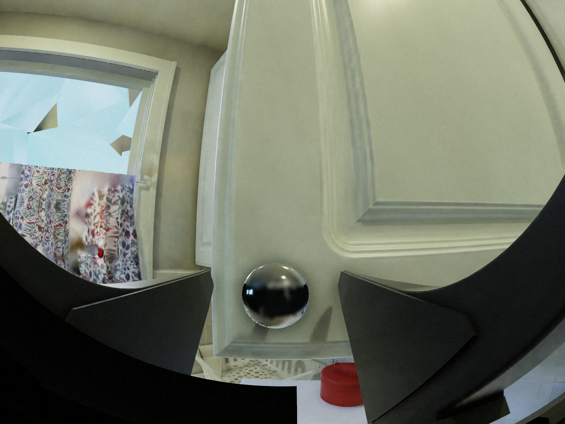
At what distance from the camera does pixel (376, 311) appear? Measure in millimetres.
roughly 77 millimetres
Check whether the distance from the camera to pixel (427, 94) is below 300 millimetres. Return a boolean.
true
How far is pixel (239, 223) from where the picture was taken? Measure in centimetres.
roughly 14.0 centimetres
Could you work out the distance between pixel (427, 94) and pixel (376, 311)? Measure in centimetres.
roughly 15.0 centimetres
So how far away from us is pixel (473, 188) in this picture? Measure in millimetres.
roughly 143 millimetres
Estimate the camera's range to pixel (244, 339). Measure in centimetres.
roughly 13.2 centimetres
